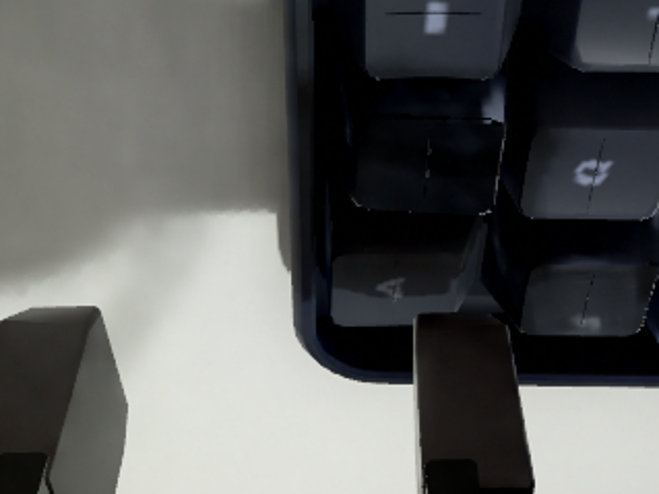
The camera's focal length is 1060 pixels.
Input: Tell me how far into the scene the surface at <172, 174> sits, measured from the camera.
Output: about 11.9 centimeters
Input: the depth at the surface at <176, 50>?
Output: about 10.7 centimeters
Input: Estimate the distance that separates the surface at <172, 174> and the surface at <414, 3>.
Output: about 4.2 centimeters
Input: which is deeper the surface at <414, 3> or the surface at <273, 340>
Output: the surface at <273, 340>
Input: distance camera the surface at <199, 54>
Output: about 10.7 centimeters
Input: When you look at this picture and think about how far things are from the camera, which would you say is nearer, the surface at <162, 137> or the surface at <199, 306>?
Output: the surface at <162, 137>
